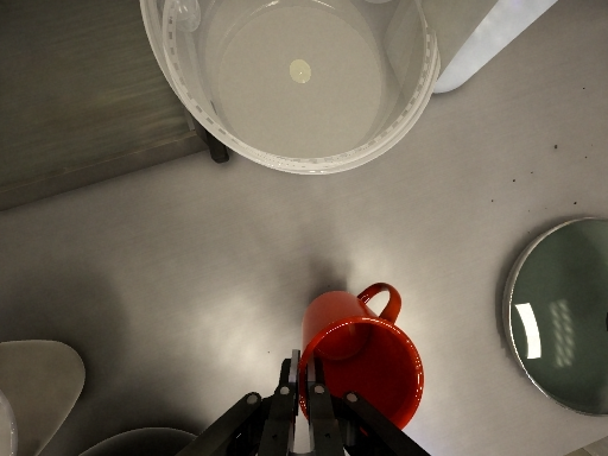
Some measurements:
Prompt: Okay, point (514,162) versus the plastic bowl seen at (407,96): which one's closer to the camera?
Response: the plastic bowl seen at (407,96)

Prompt: Let me know the depth of point (125,134). (Unit: millimetres)
Response: 226 mm

Prompt: what depth is point (489,74) at
(Unit: millimetres)
Response: 257 mm

